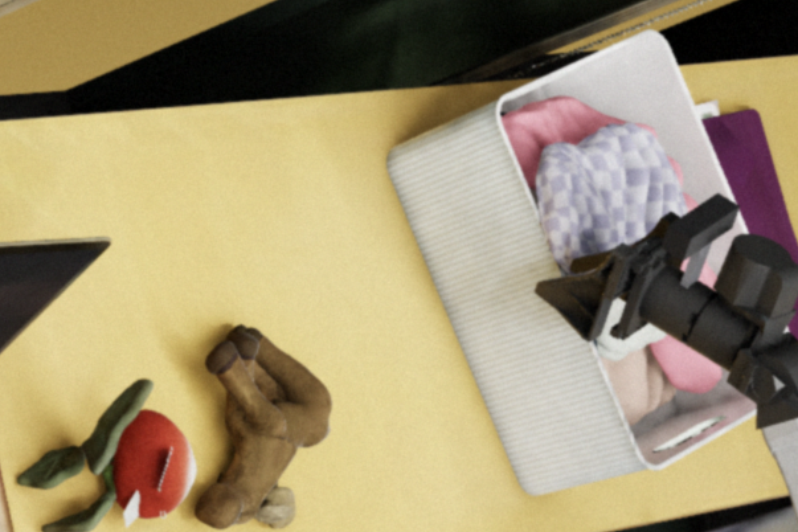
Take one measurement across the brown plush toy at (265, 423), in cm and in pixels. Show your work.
True span: about 16.9 cm
Opposite edges: (258, 521), (271, 342)
Apparent span = sqrt((271 - 258)^2 + (521 - 342)^2) = 179 px
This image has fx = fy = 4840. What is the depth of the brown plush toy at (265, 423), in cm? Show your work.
Depth = focal length * true span / apparent span = 4840 * 16.9 / 179 = 457.0 cm
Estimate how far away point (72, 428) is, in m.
4.239
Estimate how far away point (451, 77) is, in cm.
501.3
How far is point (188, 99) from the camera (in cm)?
525.5
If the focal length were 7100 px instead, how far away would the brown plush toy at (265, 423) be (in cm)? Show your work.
Depth = focal length * true span / apparent span = 7100 * 16.9 / 179 = 670.3 cm
